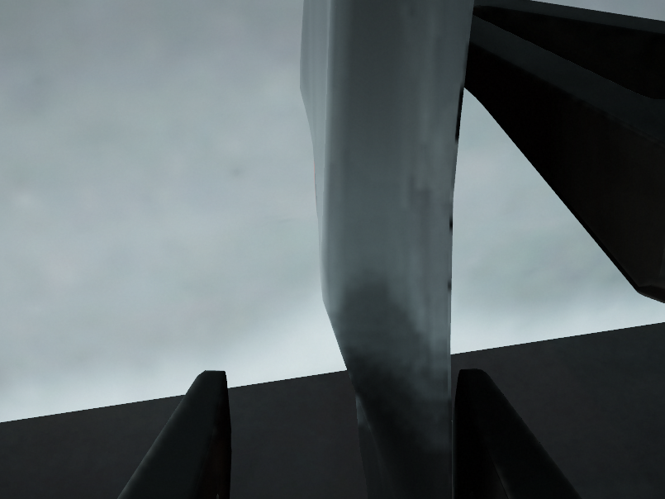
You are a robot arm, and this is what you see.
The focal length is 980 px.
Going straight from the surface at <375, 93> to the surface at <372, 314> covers 0.025 meters.
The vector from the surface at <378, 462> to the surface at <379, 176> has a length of 0.058 meters.
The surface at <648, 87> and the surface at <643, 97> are 0.036 meters apart.
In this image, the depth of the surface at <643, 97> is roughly 0.125 meters.
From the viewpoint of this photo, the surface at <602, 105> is 0.121 meters away.
